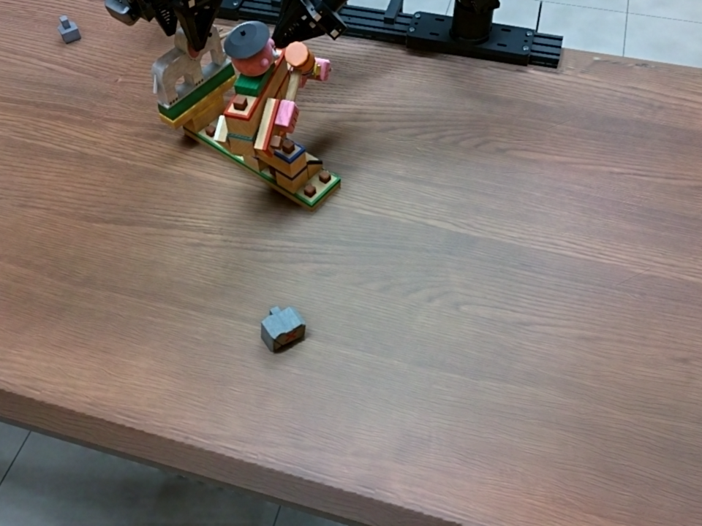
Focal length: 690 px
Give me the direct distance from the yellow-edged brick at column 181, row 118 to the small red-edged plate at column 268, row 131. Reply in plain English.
Approximately 22 cm.
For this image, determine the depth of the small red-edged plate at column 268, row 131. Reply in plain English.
81 cm.
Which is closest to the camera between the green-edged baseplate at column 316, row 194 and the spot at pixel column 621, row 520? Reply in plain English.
The spot at pixel column 621, row 520 is closer to the camera.
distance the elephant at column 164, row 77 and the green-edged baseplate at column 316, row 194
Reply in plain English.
The distance is about 25 cm.
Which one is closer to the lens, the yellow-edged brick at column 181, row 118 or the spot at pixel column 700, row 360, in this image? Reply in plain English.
The closer one is the spot at pixel column 700, row 360.
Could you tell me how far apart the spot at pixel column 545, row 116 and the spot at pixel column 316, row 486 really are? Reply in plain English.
Around 65 cm.
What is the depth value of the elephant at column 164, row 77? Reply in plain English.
The depth is 92 cm.
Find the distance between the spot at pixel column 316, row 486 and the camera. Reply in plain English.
It's roughly 73 cm from the lens.
